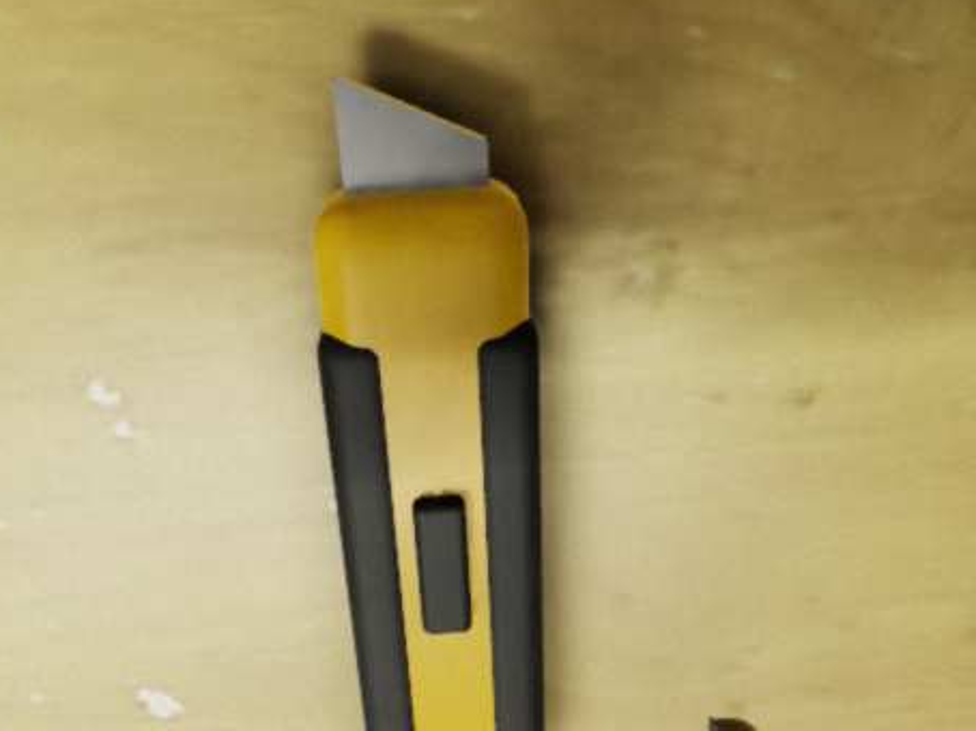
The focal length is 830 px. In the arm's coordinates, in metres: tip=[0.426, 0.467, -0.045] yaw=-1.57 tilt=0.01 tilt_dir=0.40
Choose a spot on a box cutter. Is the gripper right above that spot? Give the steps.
Box cutter: pixel (441, 347)
Going straight down, the gripper lands at: (451, 578)
Offset right in the picture: about 0.000 m
Offset up in the picture: about 0.038 m
Picture right, in the arm's axes = (cos(yaw), sin(yaw)) = (cos(-1.57), sin(-1.57)) = (0.001, -1.000)
Picture up, in the arm's axes = (-sin(yaw), cos(yaw)) = (1.000, 0.001)
Move = offset right * picture right + offset up * picture up = 0.000 * (0.001, -1.000) + 0.038 * (1.000, 0.001) = (0.038, 0.000) m
Goal = tip + move = (0.426, 0.467) + (0.038, 0.000) = (0.464, 0.467) m
Distance to move = sqrt(0.038^2 + 0.000^2) = 0.038 m
Lined up (within 0.02 m)? 0.038 >= 0.02, so no
